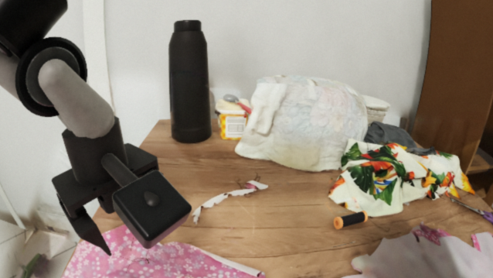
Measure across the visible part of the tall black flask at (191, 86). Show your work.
Real span ~ 9.7 cm
Endpoints: (169, 88), (209, 86)
Apparent span = sqrt((209 - 169)**2 + (88 - 86)**2) = 40 px
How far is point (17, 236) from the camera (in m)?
1.009
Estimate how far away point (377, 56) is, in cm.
61.8
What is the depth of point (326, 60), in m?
0.637
